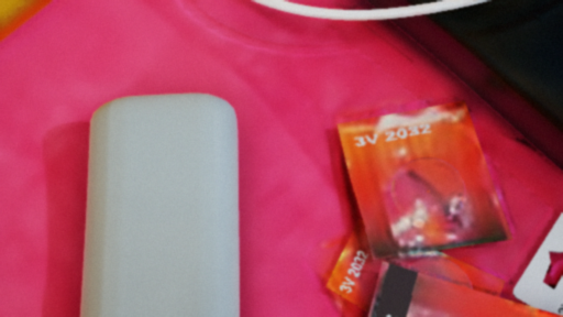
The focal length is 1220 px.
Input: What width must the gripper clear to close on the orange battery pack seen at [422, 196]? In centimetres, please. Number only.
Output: 4
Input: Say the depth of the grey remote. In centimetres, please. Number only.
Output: 37
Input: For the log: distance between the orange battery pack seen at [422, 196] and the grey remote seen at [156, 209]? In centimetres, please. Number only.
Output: 8
